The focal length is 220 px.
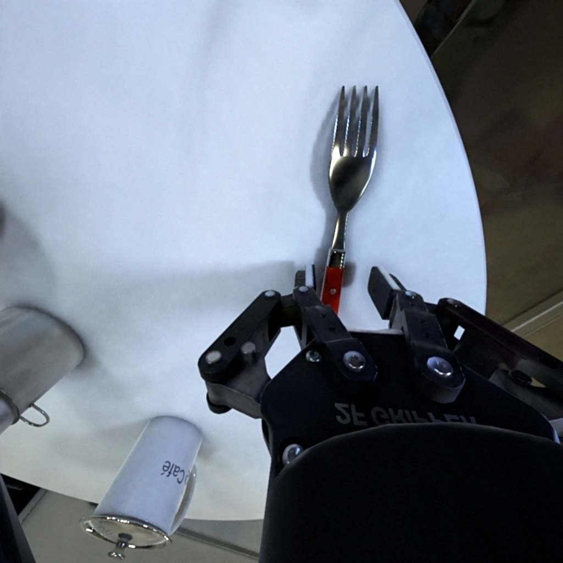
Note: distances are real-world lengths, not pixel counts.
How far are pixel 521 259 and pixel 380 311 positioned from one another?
1188 mm

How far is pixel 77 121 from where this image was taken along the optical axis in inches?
5.56

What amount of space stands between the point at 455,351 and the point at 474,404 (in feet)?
0.15

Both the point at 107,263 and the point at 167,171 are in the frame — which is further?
the point at 107,263

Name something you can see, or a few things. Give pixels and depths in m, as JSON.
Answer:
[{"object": "lid", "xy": [92, 526], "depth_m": 0.228}, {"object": "fork", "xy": [356, 167], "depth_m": 0.131}, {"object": "white mug", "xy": [170, 447], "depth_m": 0.268}]

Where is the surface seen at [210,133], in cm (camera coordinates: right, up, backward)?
(-4.5, 9.4, -13.8)

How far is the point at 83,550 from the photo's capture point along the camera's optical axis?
834mm

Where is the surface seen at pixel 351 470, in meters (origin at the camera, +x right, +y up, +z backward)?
(0.011, -0.030, -0.035)

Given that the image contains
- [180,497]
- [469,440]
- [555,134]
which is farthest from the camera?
[555,134]

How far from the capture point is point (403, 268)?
0.17 m

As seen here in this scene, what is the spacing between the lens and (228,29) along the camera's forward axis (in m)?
0.12

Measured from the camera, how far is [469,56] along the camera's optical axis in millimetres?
626

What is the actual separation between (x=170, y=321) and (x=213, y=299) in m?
0.06

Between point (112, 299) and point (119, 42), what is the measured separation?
189 mm

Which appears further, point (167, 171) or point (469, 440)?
point (167, 171)

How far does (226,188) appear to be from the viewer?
15.3 centimetres

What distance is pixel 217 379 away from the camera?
0.08m

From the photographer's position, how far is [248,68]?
4.81 inches
